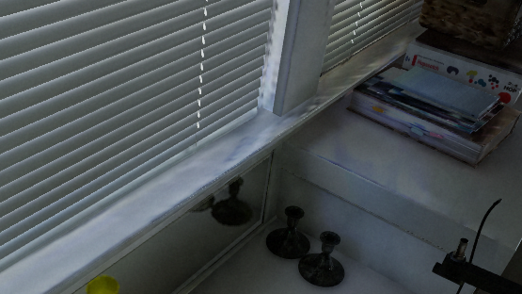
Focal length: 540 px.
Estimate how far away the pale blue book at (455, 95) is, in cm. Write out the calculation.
Physical span ≈ 18.7 cm
Opposite edges: (402, 74), (488, 109)
Apparent span = sqrt((488 - 402)^2 + (109 - 74)^2) = 93 px
Depth = focal length * physical span / apparent span = 540 * 18.7 / 93 = 108.6 cm
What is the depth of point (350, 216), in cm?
107.3
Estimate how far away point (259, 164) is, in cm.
103.1
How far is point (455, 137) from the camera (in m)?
1.035
